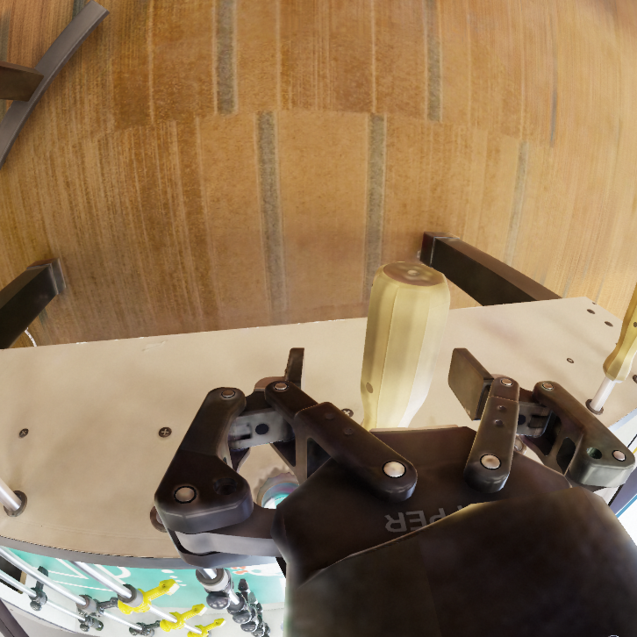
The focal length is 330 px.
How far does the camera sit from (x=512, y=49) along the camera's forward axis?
0.748m

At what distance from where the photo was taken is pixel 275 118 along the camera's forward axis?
773 mm

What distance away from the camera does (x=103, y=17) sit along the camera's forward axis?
0.446 metres

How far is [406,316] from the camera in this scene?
130mm

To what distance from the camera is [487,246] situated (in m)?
1.127

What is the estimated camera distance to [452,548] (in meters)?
0.034

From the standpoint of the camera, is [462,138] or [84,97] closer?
[84,97]

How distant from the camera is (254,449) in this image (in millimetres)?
257

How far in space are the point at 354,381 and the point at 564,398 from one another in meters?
0.249

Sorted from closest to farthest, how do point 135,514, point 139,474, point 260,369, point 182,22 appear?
point 135,514 < point 139,474 < point 260,369 < point 182,22

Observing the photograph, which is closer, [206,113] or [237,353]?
[237,353]

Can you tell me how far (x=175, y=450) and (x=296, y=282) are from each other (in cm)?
81.6

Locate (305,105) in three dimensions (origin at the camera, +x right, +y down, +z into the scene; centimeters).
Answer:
(-3.3, -57.9, 77.0)

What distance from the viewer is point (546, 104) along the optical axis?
2.861 ft

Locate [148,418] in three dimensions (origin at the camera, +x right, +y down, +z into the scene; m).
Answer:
(-0.162, 0.095, 0.276)

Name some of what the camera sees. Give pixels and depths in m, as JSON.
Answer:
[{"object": "black midfield rod", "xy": [218, 579], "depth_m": 0.255}, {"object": "foosball rod", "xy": [140, 603], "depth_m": 0.291}, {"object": "yellow midfield rod", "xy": [409, 348], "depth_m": 0.136}]

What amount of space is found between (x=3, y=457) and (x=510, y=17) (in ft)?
5.366

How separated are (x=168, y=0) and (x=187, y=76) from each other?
0.850 feet
